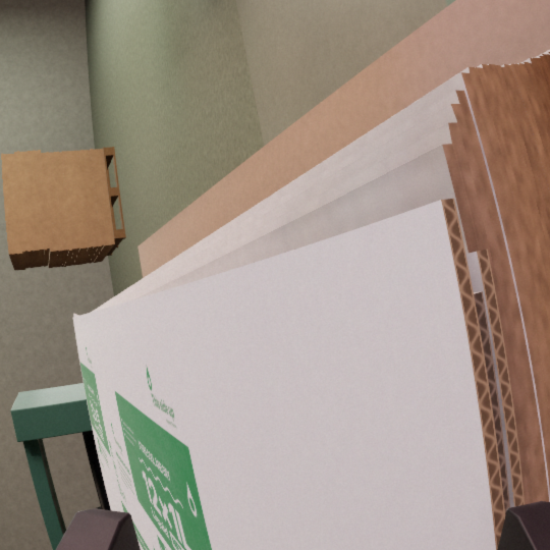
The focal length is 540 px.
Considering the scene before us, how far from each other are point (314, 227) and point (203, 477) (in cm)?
22.6

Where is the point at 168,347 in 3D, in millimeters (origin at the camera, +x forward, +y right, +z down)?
(396, -79, 55)

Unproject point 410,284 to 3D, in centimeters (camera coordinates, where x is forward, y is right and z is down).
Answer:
(14.0, 3.6, 0.3)

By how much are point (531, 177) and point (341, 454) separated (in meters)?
0.119

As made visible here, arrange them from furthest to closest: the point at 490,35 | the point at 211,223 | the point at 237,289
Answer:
the point at 211,223 > the point at 490,35 > the point at 237,289

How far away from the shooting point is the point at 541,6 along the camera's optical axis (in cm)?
28.8

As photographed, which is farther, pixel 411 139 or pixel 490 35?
pixel 490 35

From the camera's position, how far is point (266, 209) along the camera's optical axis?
301mm

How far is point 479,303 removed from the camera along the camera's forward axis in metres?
0.134

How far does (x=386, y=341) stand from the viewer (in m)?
0.153

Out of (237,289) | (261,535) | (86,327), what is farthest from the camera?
(86,327)

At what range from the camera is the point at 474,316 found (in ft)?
0.410

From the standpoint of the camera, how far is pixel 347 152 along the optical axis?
230 mm

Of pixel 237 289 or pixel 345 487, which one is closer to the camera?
pixel 345 487

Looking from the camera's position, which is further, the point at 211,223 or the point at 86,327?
the point at 86,327

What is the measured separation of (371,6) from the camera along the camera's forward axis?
1.553 metres

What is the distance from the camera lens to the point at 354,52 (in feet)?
5.507

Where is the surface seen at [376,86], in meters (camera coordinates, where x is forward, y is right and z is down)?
(0.459, 0.092, -0.169)

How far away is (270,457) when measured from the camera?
0.810 feet

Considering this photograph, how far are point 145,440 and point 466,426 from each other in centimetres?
50.3

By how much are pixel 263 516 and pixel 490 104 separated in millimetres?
227

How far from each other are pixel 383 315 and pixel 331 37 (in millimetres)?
1846
